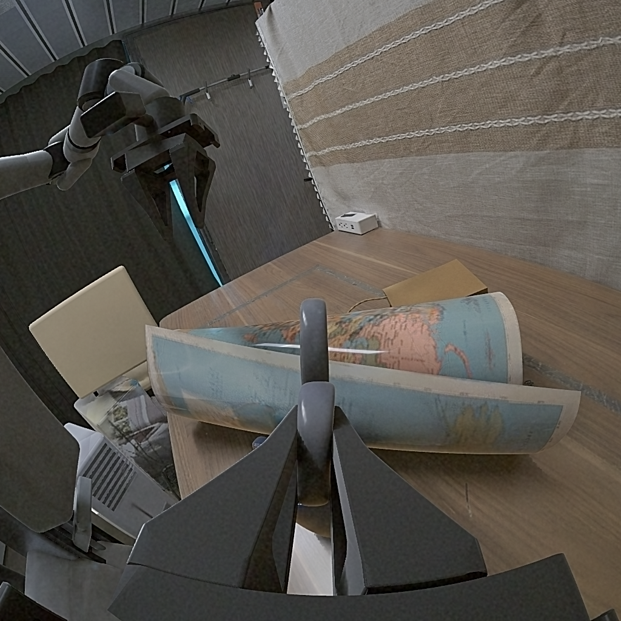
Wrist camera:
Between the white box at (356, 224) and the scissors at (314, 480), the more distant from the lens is the white box.
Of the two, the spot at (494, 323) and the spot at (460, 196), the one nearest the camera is the spot at (494, 323).
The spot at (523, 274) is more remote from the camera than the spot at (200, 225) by 233 mm.
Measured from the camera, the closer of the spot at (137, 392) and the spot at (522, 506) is the spot at (522, 506).
